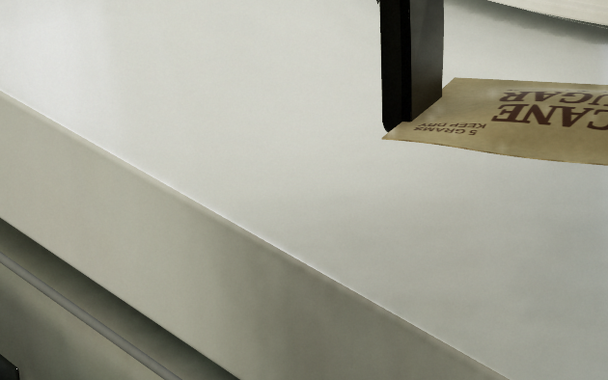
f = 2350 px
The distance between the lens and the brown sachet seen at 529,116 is 45.6 cm.
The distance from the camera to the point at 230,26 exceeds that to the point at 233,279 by 14.1 cm.
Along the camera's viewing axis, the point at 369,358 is 48.7 cm out.
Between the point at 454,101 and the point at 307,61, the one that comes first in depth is the point at 454,101.
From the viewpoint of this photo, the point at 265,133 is 58.5 cm away.
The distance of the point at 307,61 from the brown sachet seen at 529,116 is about 18.9 cm.
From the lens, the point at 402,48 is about 45.7 cm away.
